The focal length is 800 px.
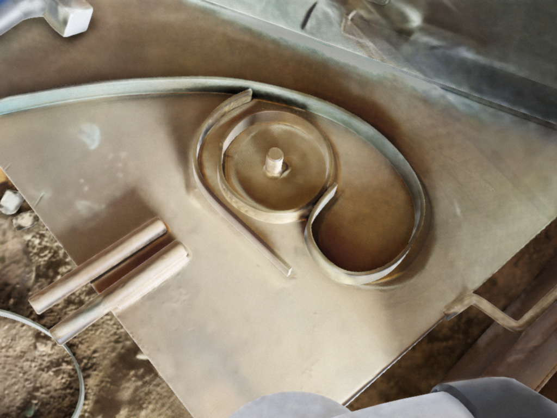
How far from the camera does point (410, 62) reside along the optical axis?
28.47 inches

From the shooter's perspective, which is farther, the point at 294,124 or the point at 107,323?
the point at 107,323

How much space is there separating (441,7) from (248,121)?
0.200 meters

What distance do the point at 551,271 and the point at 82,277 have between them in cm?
64.1

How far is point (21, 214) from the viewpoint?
3.494 ft

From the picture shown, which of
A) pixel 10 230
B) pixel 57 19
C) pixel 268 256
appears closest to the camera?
pixel 268 256

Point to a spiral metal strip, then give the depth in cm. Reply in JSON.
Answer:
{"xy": [251, 120], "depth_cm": 72.0}

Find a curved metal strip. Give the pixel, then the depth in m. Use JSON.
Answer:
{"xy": [32, 101], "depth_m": 0.708}

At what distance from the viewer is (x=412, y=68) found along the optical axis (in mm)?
730

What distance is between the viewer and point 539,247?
1.135 metres

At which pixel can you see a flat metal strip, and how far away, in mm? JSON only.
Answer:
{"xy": [82, 389], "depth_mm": 971}

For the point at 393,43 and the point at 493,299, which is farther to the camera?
the point at 493,299

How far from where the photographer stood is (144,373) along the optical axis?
3.301ft

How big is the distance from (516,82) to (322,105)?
6.72 inches

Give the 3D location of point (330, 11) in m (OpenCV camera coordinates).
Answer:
(0.046, -0.175, 0.705)

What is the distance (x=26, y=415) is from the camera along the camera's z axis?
3.204ft

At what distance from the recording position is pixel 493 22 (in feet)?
2.327

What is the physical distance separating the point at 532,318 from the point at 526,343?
100 mm

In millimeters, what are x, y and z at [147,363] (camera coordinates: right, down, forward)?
(-167, 196, 1011)

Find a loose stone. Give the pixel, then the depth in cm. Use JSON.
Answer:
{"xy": [9, 201], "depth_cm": 107.0}

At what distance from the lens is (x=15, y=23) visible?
2.407ft

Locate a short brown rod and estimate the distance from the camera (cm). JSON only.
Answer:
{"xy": [55, 288], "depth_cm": 63.5}
